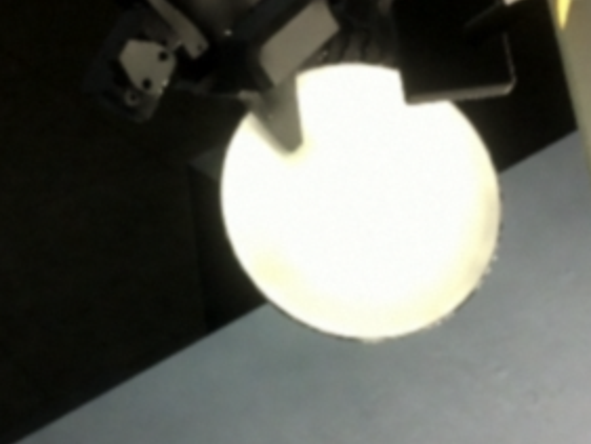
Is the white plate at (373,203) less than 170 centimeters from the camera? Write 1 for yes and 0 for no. 1
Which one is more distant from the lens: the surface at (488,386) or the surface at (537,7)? surface at (488,386)
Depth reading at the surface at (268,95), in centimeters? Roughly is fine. 68
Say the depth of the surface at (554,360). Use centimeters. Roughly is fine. 93
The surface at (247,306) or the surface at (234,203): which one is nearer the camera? surface at (234,203)
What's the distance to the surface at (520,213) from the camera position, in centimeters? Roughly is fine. 111
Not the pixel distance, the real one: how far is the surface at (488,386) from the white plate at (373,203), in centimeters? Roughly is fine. 28
